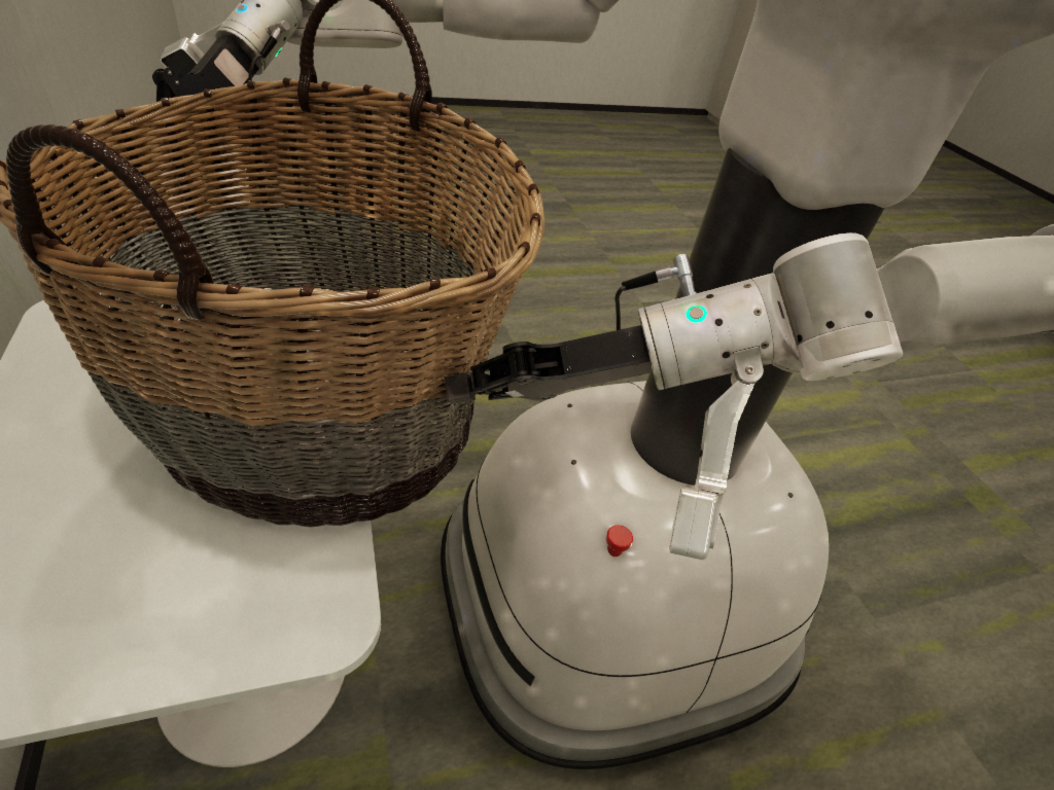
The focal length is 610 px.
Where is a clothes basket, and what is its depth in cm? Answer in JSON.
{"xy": [343, 363], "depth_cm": 40.7}
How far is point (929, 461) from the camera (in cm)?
167.3
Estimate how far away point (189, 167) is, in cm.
63.7
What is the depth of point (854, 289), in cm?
37.0
